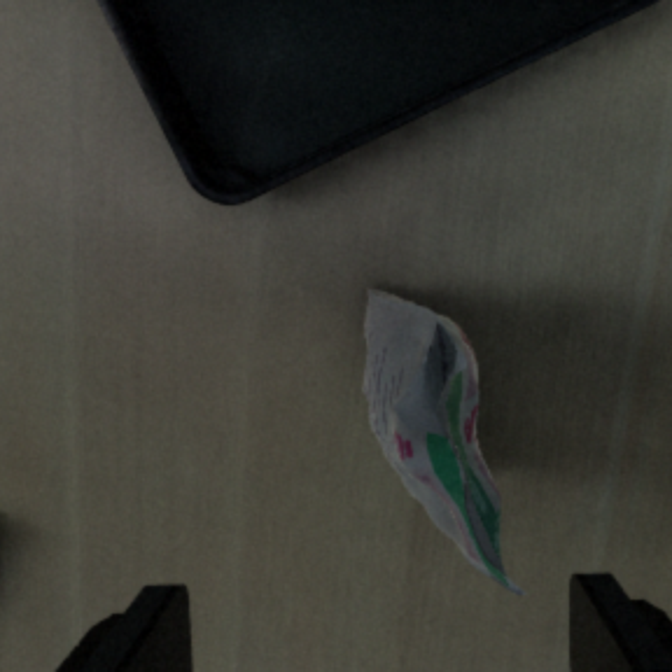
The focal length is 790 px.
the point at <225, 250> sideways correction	7.9 cm left
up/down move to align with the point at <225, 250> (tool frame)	7.2 cm up
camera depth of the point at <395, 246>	38.3 cm
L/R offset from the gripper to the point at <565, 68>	8.2 cm right
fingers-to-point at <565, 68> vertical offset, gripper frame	15.4 cm up
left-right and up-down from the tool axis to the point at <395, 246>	0.4 cm right / 7.4 cm up
